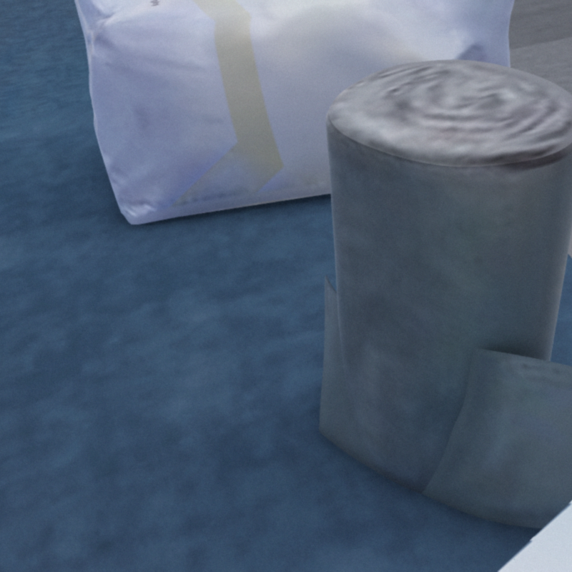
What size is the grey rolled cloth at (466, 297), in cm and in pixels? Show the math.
True size ≈ 14.2 cm
Edge pixels: (461, 511), (472, 60)
Size in the image = √((472 - 461)² + (511 - 60)²) = 451 px
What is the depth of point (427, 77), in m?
0.29
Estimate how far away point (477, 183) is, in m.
0.25
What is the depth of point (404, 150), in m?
0.25
